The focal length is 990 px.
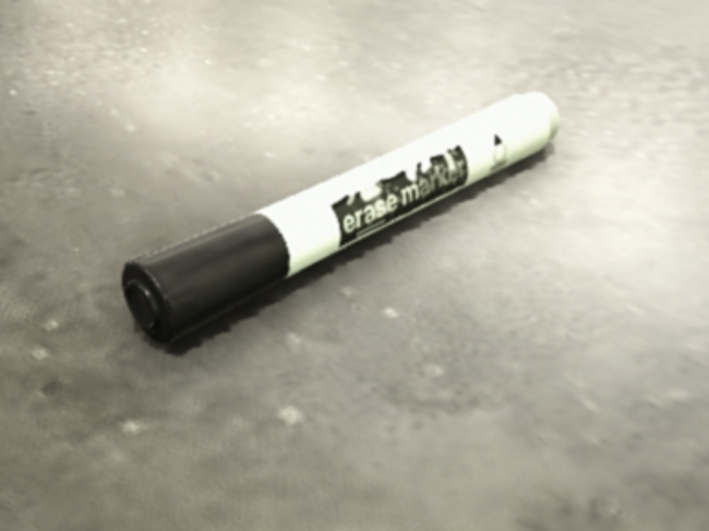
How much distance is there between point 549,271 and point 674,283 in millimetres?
29

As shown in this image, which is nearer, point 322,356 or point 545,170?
point 322,356

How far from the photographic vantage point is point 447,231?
0.24m

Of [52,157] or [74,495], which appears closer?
[74,495]

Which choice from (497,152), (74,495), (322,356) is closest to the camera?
(74,495)

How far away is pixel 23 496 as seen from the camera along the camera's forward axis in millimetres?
172

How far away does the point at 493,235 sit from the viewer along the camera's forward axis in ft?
0.79

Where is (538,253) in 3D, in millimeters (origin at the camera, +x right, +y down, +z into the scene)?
(44, -3, 236)

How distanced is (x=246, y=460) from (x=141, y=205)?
0.09 metres

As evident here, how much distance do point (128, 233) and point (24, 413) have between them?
61mm

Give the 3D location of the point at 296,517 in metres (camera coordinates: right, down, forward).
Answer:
(-0.010, 0.044, 0.171)

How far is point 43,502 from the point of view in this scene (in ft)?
0.56

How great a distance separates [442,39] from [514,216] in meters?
0.11

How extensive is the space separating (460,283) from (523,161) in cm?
5.9

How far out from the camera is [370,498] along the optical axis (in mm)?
175

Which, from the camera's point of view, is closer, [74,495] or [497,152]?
[74,495]

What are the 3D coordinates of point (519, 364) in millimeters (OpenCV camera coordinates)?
(34, 20, 205)

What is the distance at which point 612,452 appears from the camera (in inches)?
7.32

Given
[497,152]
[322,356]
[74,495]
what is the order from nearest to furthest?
1. [74,495]
2. [322,356]
3. [497,152]

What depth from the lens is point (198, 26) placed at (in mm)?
335

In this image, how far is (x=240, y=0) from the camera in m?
0.35

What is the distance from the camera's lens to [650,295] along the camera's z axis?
22.5cm
